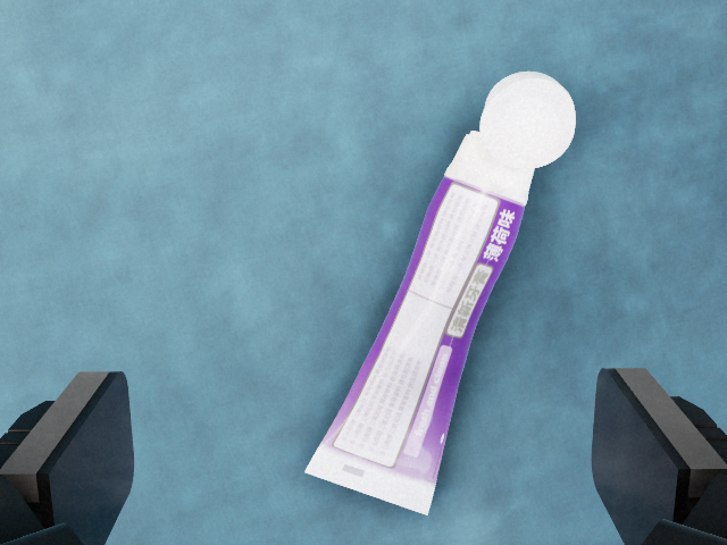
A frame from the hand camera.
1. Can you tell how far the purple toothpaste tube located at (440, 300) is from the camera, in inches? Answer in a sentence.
Looking through the camera, the purple toothpaste tube located at (440, 300) is about 12.7 in away.
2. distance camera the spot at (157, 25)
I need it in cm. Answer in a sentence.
The spot at (157, 25) sits 33.8 cm from the camera.
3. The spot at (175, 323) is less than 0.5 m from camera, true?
yes
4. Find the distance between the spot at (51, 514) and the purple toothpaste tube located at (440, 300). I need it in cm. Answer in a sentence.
Taking depth into account, the spot at (51, 514) and the purple toothpaste tube located at (440, 300) are 22.3 cm apart.
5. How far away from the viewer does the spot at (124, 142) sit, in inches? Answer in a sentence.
In camera coordinates, the spot at (124, 142) has a depth of 13.5 in.
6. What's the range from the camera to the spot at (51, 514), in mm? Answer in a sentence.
In camera coordinates, the spot at (51, 514) has a depth of 111 mm.
